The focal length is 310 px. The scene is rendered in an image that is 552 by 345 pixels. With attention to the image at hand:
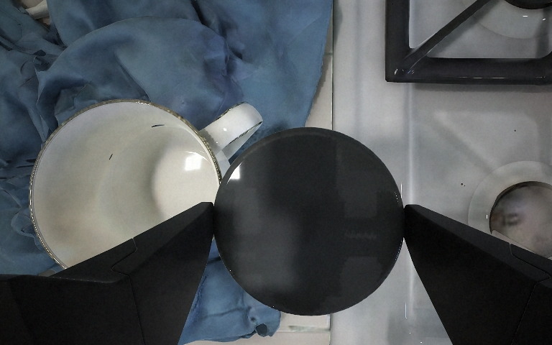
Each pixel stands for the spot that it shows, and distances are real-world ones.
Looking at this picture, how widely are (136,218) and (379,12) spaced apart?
255mm

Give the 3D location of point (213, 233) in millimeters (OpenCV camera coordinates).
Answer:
(-22, 22, 109)

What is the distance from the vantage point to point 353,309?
0.814 ft

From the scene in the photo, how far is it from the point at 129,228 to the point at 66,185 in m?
0.054

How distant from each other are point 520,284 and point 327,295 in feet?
0.192

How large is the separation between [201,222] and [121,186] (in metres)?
0.150

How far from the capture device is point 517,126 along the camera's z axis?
27.8 centimetres

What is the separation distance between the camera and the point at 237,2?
0.226 metres

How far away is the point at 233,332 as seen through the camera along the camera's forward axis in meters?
0.218

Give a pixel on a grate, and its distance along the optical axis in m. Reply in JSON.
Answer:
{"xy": [408, 58], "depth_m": 0.237}

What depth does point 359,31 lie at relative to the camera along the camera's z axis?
0.839 ft

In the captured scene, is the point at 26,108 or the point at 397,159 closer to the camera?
the point at 26,108

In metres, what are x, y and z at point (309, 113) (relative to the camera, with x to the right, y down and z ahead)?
(0.027, -0.047, 0.243)

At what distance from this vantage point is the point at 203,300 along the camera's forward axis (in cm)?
21.6

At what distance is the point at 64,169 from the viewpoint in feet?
0.516

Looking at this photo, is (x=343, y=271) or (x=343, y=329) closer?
(x=343, y=271)

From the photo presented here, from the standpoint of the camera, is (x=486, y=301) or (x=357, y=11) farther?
(x=357, y=11)

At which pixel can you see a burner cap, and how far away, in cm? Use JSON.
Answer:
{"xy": [277, 207], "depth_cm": 10.6}

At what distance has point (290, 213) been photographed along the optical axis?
0.106 m
